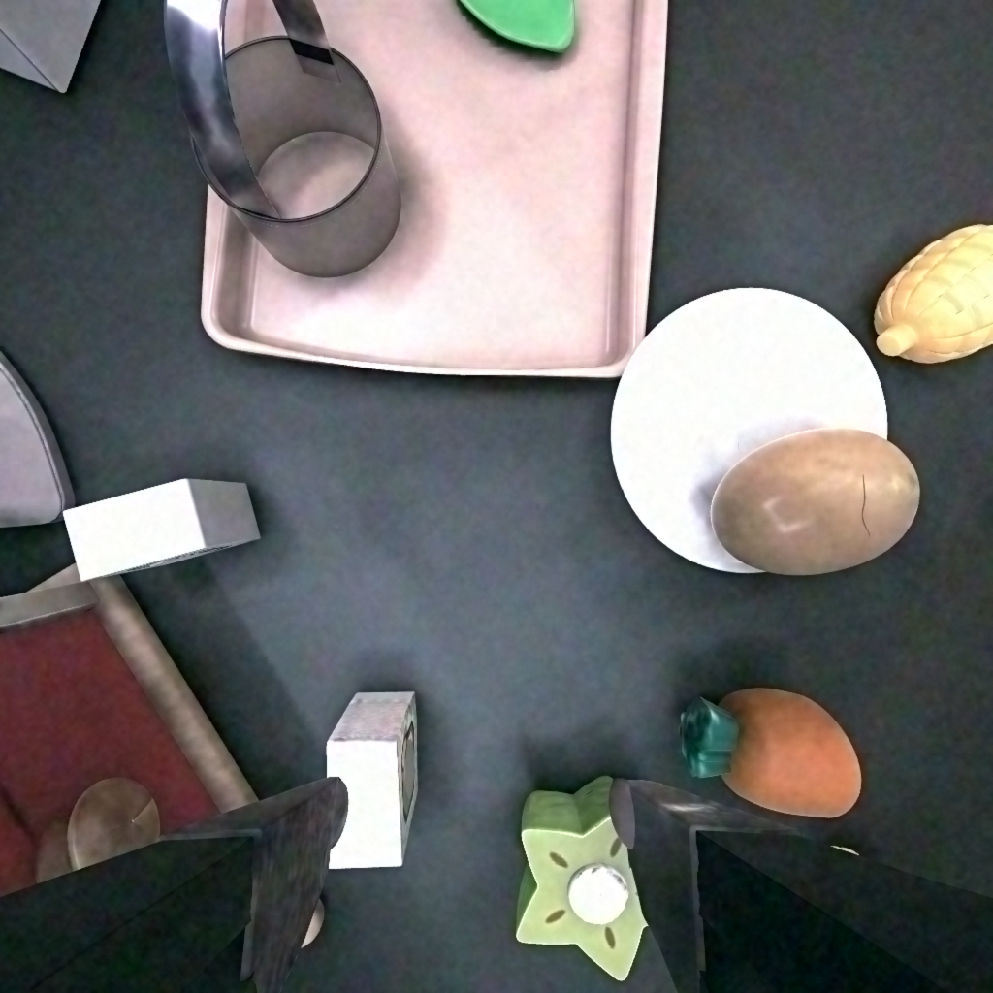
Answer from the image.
Based on this wrist cam shot, is the toy carrot left of where the TCP is now? Return a boolean. false
need to line the fingers up with the brown oval toy located at <832, 504>, which way, left or right? right
Give the vertical distance between the gripper's pointing direction and point <856, 260> in the hand-mounted camera view. In cm, please. up by 14.2 cm
How far is the white box located at <134, 537> from the end effector fingertips? In cm, please. 11.7 cm
Does the ray from the fingers go within 4 cm of point <321, 744>? Return a boolean. false
How far off is the grey cylinder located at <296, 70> from the hand's fingertips? In cm, please. 20.2 cm
how far is the brown oval toy located at <832, 504> in front of gripper along the direction its pointing
In cm, please. 4.0 cm
